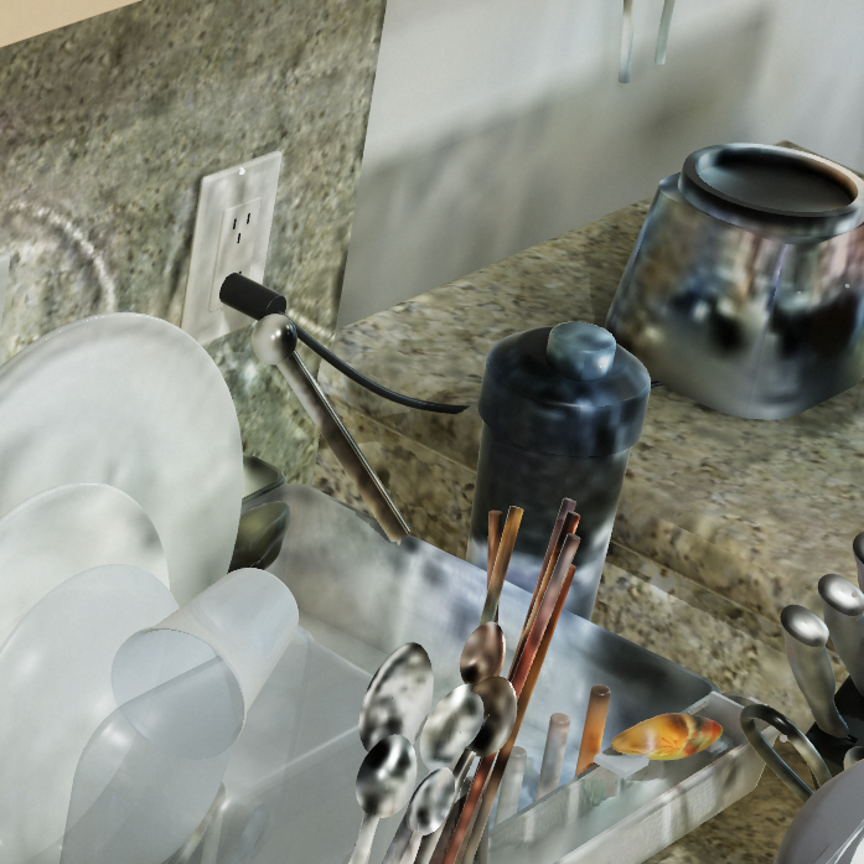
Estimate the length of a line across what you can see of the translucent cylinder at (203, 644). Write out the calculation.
Physical span: about 6.0 cm
Opposite edges: (161, 621), (266, 679)
Span in the image = sqrt((266 - 161)^2 + (679 - 621)^2) = 120 px
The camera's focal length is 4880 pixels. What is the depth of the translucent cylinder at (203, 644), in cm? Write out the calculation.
Depth = focal length * physical span / span in the image = 4880 * 6.0 / 120 = 244.0 cm
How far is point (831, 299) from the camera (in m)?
2.927
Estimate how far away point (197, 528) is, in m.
2.636
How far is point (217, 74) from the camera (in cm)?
274.4
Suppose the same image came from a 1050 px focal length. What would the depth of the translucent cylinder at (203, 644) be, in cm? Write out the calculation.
Depth = focal length * physical span / span in the image = 1050 * 6.0 / 120 = 52.5 cm
